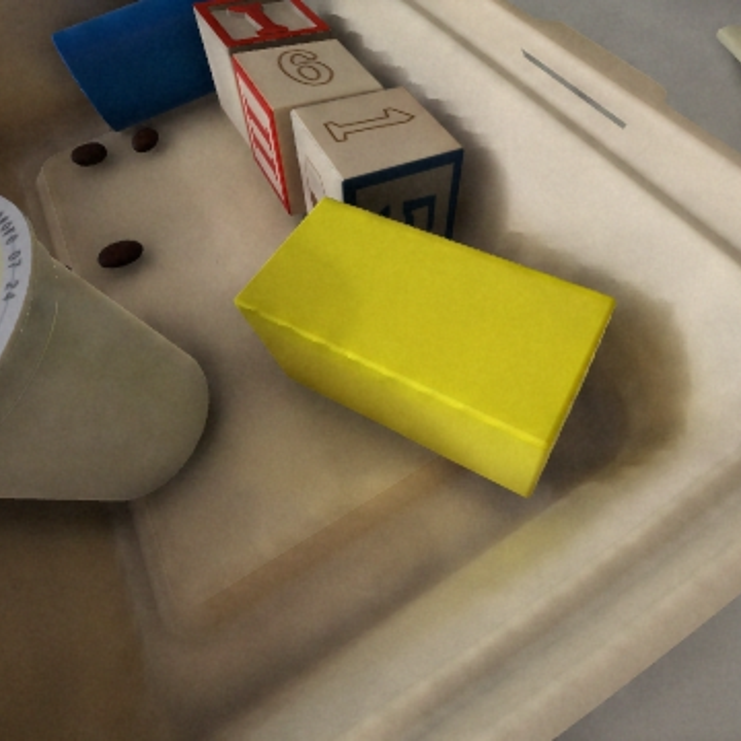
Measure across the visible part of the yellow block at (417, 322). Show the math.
Real span ≈ 3.9 cm
Edges: (373, 419), (454, 242)
Span in the image = √((454 − 373)² + (419 − 242)²) = 195 px
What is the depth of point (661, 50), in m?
0.173
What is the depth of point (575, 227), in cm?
9.8
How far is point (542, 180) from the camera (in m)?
0.102
